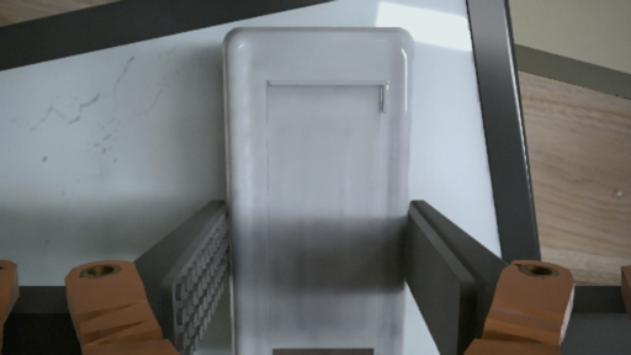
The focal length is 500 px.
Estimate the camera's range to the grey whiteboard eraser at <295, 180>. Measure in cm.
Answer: 13.2
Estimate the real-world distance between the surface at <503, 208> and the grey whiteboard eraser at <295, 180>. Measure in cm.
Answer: 8.8
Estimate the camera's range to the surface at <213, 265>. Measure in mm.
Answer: 118
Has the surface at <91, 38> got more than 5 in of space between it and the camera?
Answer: yes
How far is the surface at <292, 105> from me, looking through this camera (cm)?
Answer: 12.9
